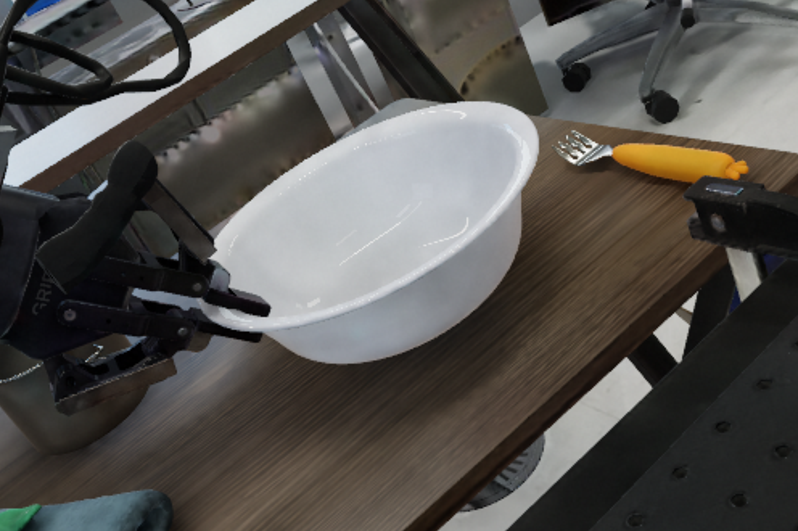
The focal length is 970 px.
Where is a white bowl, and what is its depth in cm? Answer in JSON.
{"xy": [386, 240], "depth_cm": 62.2}
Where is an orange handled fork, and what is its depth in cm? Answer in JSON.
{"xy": [652, 164], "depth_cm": 59.2}
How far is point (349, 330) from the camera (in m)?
0.481
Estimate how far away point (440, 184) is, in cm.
61.1
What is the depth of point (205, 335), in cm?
50.9
